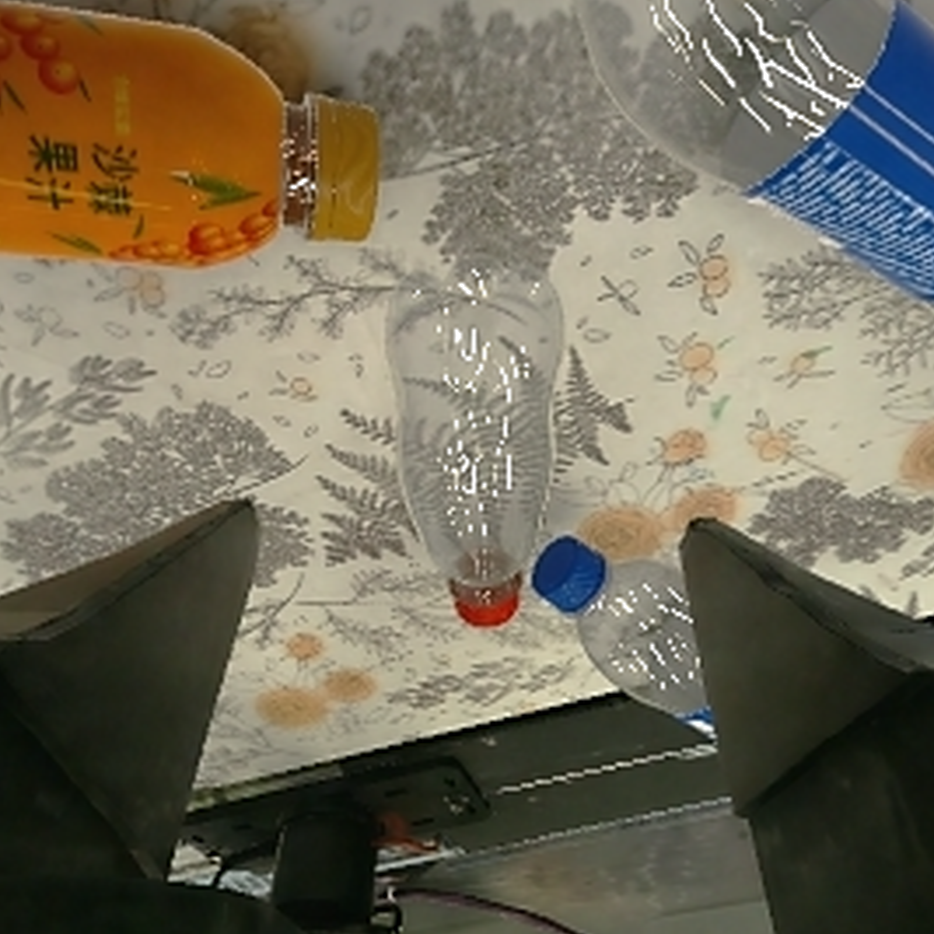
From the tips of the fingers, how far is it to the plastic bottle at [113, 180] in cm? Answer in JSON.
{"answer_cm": 12.4}
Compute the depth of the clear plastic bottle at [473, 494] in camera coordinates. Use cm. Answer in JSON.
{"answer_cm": 25.8}
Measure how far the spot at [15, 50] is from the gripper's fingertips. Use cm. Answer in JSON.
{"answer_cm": 15.1}
